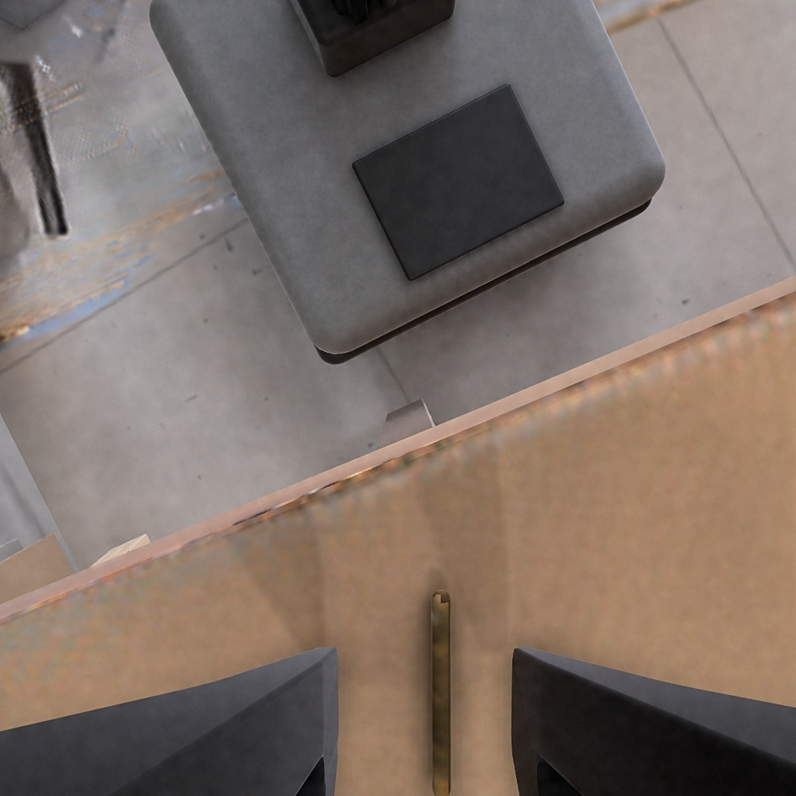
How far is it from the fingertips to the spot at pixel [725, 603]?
approx. 1.8 in
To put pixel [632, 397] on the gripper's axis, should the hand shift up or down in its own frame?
up
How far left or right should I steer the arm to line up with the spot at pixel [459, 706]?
right 0.2 in
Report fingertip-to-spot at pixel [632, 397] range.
approx. 2.0 in
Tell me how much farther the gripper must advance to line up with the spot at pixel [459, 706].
approx. 0.3 in
